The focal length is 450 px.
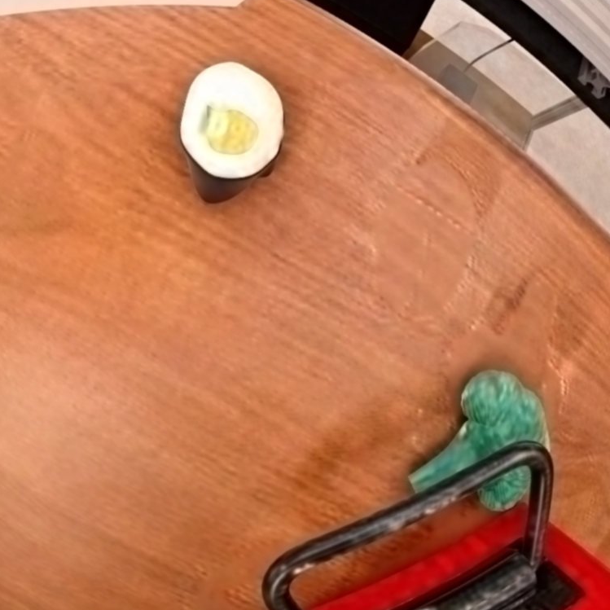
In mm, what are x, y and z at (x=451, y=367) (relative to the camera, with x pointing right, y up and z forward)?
(55, -24, 164)

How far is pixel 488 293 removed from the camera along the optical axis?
0.539 feet

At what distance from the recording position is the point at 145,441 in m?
0.145

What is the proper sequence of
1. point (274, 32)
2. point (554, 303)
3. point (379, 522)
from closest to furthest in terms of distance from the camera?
point (379, 522), point (274, 32), point (554, 303)

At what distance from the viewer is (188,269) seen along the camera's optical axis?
14.3 cm

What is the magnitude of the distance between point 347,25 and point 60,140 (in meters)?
0.114

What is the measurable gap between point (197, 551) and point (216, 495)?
2.7cm

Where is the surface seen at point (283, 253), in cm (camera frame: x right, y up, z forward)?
(-0.7, 1.7, 14.8)

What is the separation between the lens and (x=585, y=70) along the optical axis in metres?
0.207

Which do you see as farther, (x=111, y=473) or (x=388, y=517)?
(x=111, y=473)

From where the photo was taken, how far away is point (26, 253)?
0.433 feet

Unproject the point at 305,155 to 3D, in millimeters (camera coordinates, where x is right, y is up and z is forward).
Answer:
(1, 50, 147)

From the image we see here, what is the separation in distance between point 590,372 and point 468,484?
101mm

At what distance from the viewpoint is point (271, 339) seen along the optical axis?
0.150 metres

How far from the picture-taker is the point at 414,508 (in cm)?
12.0

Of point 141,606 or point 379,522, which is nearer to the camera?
point 379,522

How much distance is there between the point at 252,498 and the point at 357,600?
6.6cm

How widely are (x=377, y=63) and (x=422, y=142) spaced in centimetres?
3.3

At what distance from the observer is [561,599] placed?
0.117 m

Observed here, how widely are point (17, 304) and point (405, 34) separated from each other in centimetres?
37.0

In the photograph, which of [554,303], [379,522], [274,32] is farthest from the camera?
[554,303]

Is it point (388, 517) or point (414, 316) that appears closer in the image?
point (388, 517)

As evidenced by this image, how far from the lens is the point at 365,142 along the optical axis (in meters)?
0.151
